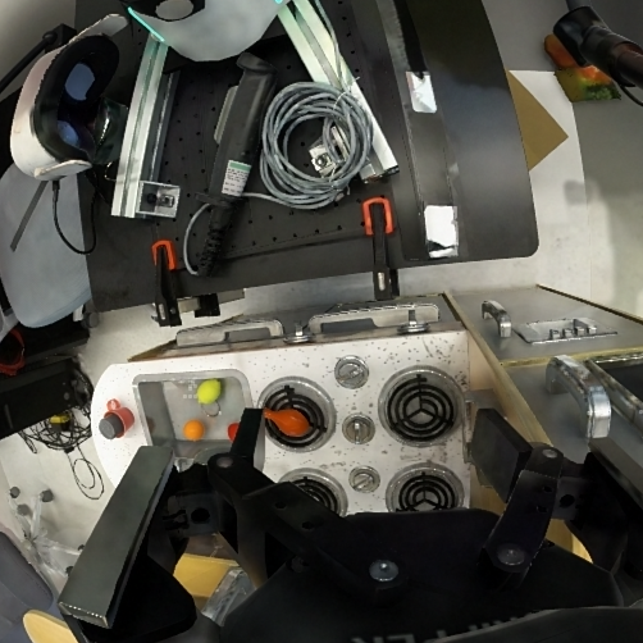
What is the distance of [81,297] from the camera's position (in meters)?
0.861

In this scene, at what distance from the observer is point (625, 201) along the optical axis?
3.073 feet

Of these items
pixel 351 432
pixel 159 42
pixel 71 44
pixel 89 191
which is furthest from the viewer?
pixel 351 432

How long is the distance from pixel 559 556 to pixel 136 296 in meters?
0.554

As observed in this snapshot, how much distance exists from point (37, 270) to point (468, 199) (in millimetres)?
971

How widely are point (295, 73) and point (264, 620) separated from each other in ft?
1.615

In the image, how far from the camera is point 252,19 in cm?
35.2

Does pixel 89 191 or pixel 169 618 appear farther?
pixel 89 191

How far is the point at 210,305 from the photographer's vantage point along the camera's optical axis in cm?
56.7

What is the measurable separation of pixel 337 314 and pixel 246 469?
650 millimetres

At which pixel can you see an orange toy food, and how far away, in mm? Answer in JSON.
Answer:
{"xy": [288, 424], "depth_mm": 614}

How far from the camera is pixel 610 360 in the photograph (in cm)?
32.7

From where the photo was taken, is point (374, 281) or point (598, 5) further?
point (598, 5)

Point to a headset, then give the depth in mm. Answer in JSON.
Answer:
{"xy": [83, 68], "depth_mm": 383}

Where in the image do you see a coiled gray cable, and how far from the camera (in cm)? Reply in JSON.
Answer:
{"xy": [319, 186], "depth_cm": 37.9}

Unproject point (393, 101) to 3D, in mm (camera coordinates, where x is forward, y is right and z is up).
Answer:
(407, 82, 243)

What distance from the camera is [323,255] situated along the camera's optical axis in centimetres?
45.6

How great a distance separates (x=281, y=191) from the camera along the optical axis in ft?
1.454

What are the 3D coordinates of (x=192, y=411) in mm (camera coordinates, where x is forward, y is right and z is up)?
(786, -259, -181)

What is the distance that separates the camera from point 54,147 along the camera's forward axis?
1.109 feet
